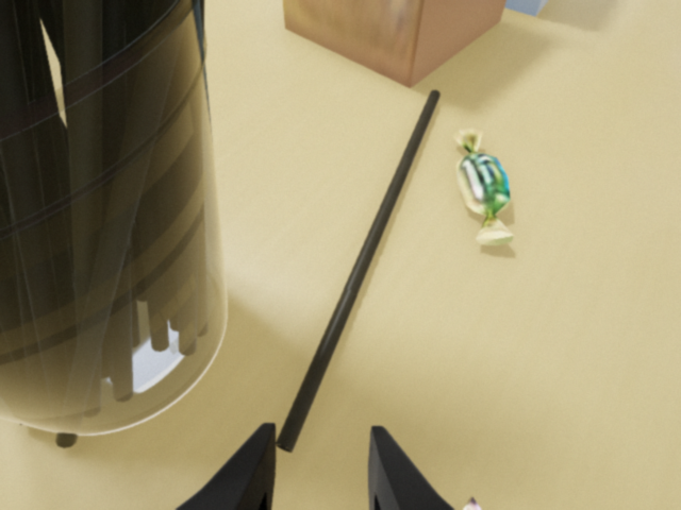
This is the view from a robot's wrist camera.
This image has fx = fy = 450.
How far into the scene is the black straw at (334, 333), counting from the camera?
Answer: 15.9 cm
How far from the camera would you say the spot at (313, 12) is?
Answer: 27.1 cm
If I'm looking through this camera, how far away is the green wrapped candy at (486, 191)?
Answer: 19.5 cm
Find the distance between the green wrapped candy at (486, 191) and the black straw at (334, 333).
Answer: 9.2 cm
Taking 3.9 cm as the threshold, is the spot at (26, 69) beyond it from the camera? Reply YES or NO.
Answer: YES
